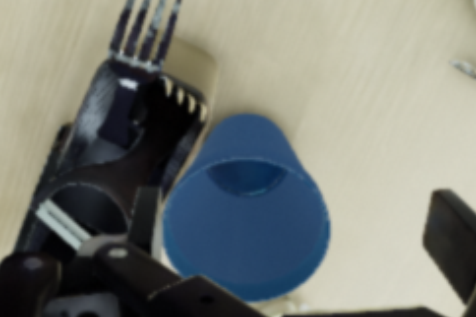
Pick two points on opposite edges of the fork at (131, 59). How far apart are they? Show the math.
Physical size ≈ 2.5 cm
Endpoints: (108, 51), (161, 70)
Size in pixels = √((161 − 108)² + (70 − 51)²) = 56 px
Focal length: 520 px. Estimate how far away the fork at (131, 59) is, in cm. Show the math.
Distance from the camera = focal length × physical size / size in pixels = 520 × 2.5 / 56 = 23.2 cm
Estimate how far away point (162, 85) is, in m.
0.25
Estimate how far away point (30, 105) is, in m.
0.37
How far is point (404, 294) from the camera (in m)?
0.40
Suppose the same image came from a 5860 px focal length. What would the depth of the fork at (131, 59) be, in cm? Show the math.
Distance from the camera = focal length × physical size / size in pixels = 5860 × 2.5 / 56 = 261.6 cm
